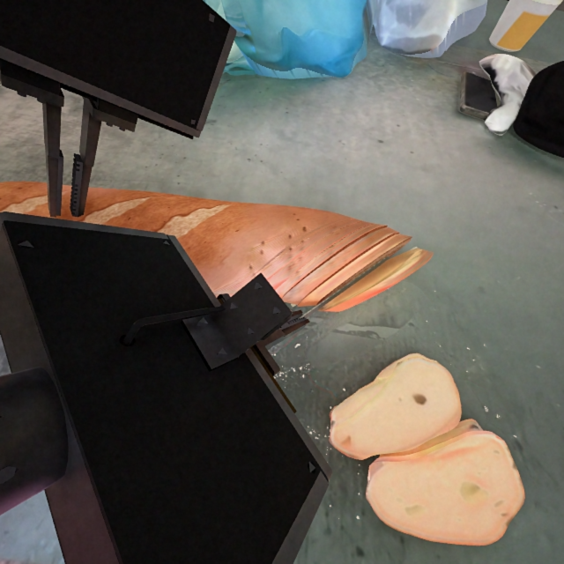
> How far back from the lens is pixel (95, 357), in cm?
Approximately 8.1 cm.
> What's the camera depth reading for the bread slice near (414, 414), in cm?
Approximately 20.4 cm.
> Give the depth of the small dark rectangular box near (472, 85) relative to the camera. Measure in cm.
Approximately 50.6 cm.
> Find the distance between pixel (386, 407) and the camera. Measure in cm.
Approximately 20.6 cm.
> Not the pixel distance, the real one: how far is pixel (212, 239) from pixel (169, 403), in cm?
Approximately 16.3 cm.
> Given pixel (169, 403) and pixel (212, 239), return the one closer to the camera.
Pixel (169, 403).
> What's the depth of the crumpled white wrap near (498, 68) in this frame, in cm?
Approximately 47.7 cm.
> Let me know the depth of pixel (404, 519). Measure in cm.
Approximately 17.2 cm.
